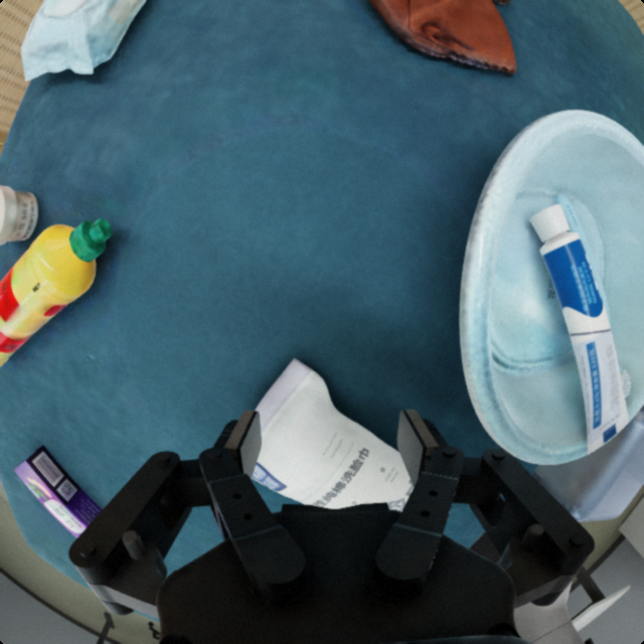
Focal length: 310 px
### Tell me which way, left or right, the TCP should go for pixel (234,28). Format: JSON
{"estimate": "left"}

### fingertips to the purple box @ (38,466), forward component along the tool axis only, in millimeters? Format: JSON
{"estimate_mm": 62}

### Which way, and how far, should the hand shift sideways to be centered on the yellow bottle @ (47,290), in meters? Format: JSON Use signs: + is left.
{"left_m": 0.198}

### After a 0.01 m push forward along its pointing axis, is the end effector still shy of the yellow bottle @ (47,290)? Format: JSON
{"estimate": true}

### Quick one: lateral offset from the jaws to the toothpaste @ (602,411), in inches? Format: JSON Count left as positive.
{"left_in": -8.6}

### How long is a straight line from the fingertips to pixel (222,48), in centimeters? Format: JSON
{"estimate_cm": 28.4}

